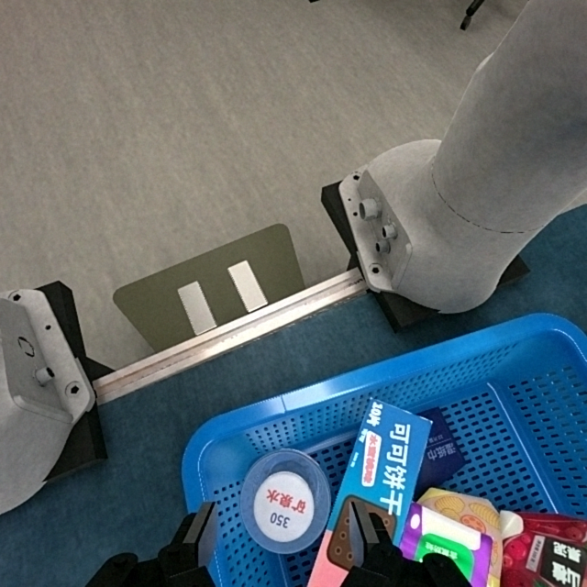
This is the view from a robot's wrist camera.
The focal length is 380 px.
point <22, 286> distance from lens (cm): 126.9
point <391, 481> compared to the blue basket near <514, 349>, nearer: point <391, 481>
distance camera to point <167, 390> (cm): 40.8
the blue basket near <514, 349> distance from point <53, 577> (cm): 46.7
range to point <53, 577> (cm): 34.3
point <337, 432> observed depth (cm): 38.5
camera range to point <364, 349> (cm): 42.6
